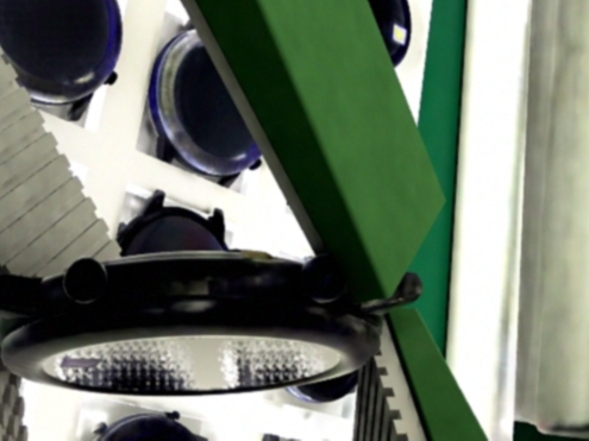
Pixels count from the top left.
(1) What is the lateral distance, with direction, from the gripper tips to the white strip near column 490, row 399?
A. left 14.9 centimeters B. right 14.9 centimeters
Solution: B.
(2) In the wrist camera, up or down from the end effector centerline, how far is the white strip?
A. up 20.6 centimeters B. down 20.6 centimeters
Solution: B.
